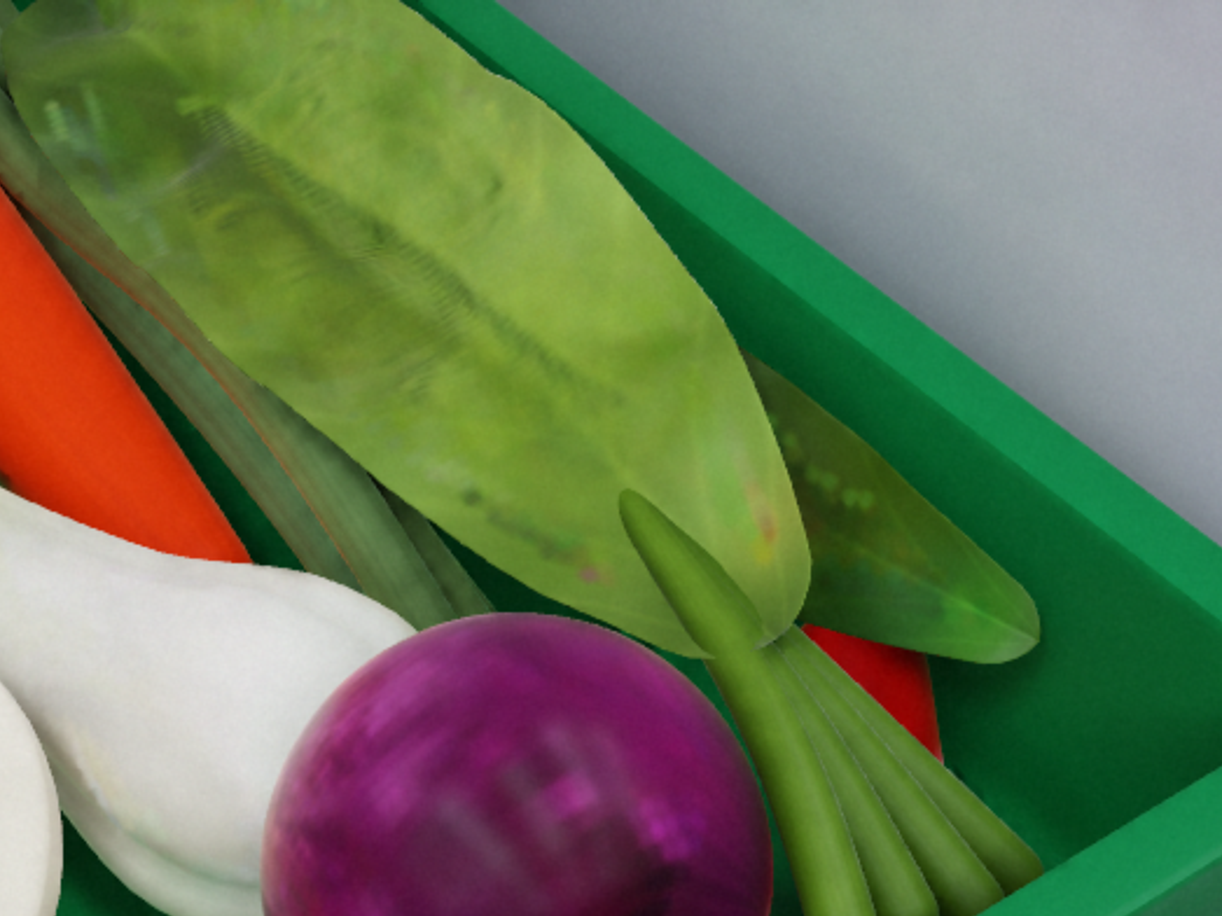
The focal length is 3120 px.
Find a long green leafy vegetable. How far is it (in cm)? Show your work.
Position in the image: (683, 459)
Edges: (445, 530), (694, 280)
Apparent span = √((694 − 445)² + (530 − 280)²) = 353 px
True span ≈ 5.4 cm
Depth = focal length × true span ÷ apparent span = 3120 × 5.4 ÷ 353 = 47.7 cm
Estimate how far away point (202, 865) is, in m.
0.437
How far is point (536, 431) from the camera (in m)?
0.451
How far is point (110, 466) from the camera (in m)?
0.508
